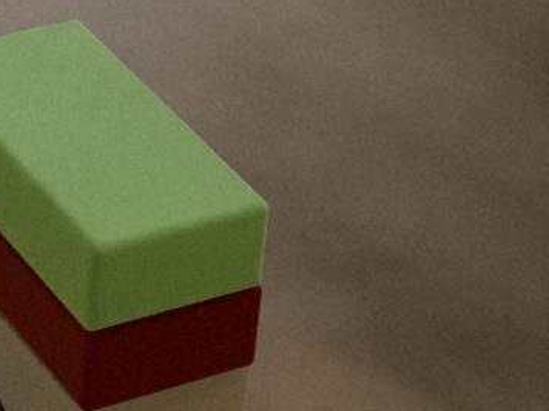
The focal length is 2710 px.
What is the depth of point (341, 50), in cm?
55.7
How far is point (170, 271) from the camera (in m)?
0.393
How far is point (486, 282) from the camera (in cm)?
48.8
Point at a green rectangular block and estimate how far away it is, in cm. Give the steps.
Location: (158, 217)
Endpoints: (7, 240), (163, 103)
Apparent size = sqrt((163 - 7)^2 + (240 - 103)^2) = 208 px
Physical size: about 3.3 cm
Distance from the camera = focal length * physical size / apparent size = 2710 * 3.3 / 208 = 43.0 cm
